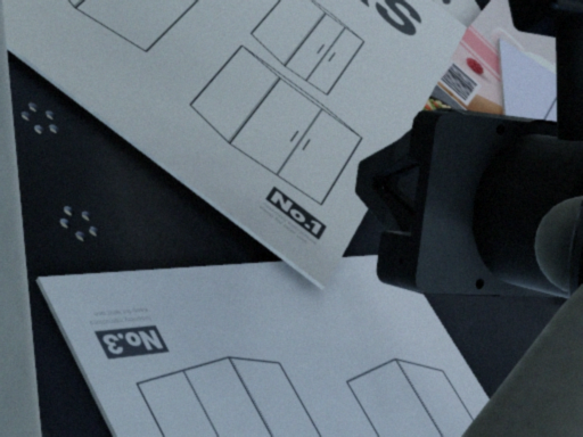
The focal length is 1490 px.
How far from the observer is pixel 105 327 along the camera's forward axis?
1.775 ft

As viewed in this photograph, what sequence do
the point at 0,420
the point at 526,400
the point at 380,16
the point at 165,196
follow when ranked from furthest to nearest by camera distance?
the point at 380,16, the point at 165,196, the point at 526,400, the point at 0,420

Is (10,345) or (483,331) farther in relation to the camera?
(483,331)

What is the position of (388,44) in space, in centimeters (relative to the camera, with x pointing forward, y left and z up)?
(80.2, -5.2, 9.3)

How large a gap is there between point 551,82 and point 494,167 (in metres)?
0.37

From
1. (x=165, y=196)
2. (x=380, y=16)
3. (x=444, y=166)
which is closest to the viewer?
(x=444, y=166)

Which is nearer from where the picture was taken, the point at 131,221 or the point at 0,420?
the point at 0,420

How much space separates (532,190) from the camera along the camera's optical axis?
0.52 metres

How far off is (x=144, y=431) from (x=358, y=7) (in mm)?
360

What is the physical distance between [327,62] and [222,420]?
26.1cm

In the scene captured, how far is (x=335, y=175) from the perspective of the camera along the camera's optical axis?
0.69m

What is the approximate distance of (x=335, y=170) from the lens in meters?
0.69

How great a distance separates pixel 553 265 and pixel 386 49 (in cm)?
39.9

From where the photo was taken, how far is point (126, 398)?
524 millimetres

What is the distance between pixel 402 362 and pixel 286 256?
0.07 meters

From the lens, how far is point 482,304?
0.70 meters

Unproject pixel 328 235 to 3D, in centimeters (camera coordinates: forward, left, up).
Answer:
(65.0, -1.6, -0.7)

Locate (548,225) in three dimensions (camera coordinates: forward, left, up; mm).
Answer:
(414, -71, -2)

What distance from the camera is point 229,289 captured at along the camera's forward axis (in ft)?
1.96

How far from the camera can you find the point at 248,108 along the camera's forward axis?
68.2 cm

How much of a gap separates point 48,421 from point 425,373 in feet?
0.64

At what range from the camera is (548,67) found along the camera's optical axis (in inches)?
35.72
